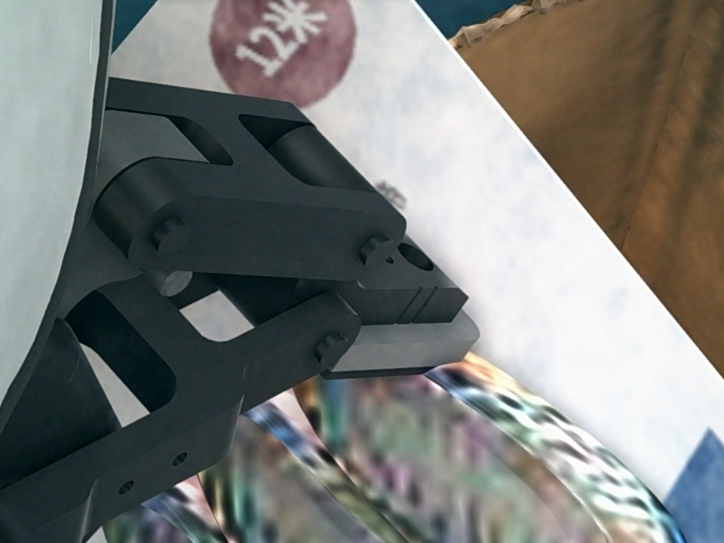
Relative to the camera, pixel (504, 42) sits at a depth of 0.670 meters.
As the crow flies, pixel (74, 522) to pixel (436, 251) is 0.099 meters.
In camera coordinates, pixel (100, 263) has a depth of 0.418 meters.
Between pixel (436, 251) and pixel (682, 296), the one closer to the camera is pixel (436, 251).
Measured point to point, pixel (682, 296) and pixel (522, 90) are 0.109 meters apart.
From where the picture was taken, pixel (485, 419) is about 0.483 meters away.
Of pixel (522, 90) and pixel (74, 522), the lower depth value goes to pixel (74, 522).
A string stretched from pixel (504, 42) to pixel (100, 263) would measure 0.264 meters.
